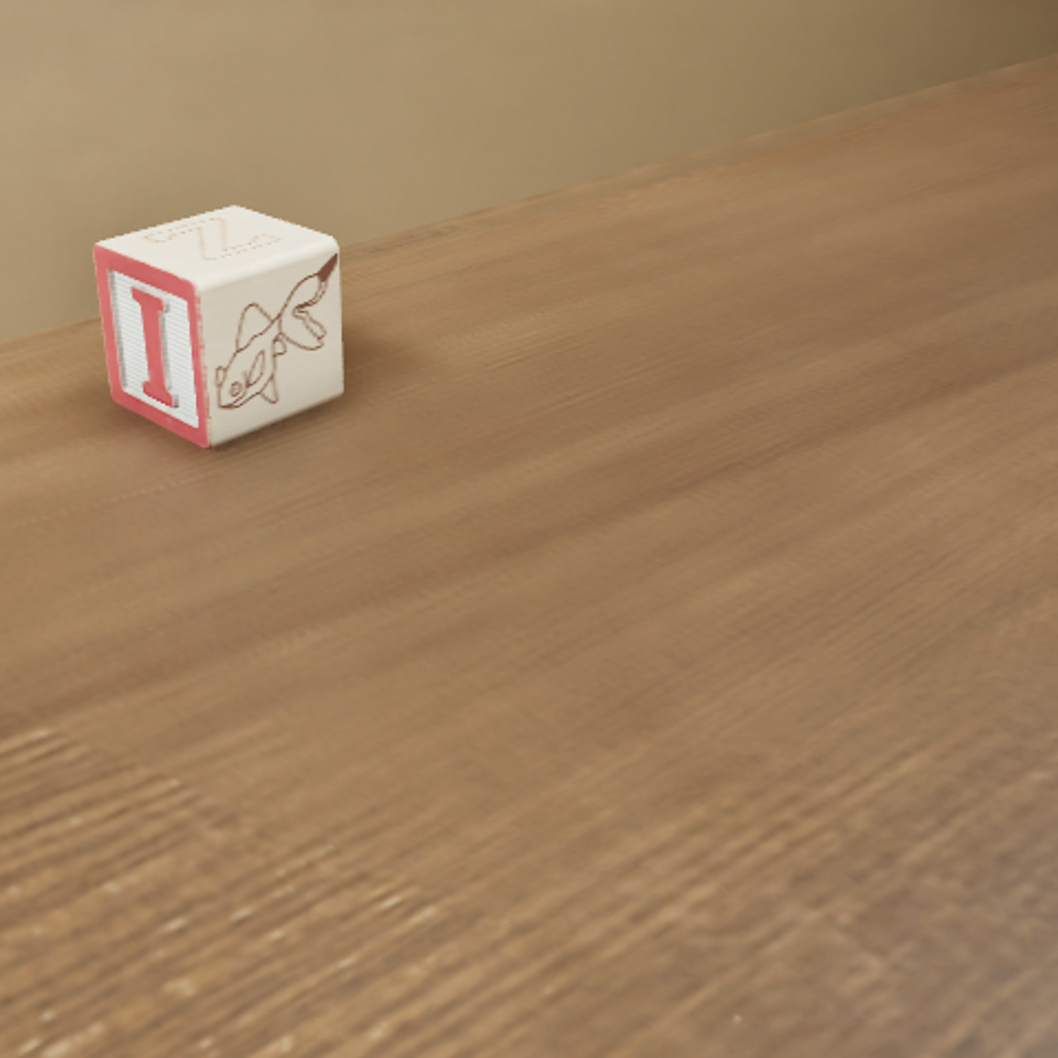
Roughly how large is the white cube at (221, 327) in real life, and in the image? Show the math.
Physical size ≈ 4.2 cm
Edge pixels: (103, 342), (341, 312)
Size in the image = √((341 − 103)² + (342 − 312)²) = 240 px
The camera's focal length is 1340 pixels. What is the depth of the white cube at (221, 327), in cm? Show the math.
Depth = focal length × physical size ÷ size in the image = 1340 × 4.2 ÷ 240 = 23.4 cm
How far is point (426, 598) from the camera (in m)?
0.182
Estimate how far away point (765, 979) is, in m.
0.124
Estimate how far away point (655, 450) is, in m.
0.219
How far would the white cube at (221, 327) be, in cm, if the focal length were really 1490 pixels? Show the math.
Depth = focal length × physical size ÷ size in the image = 1490 × 4.2 ÷ 240 = 26.1 cm
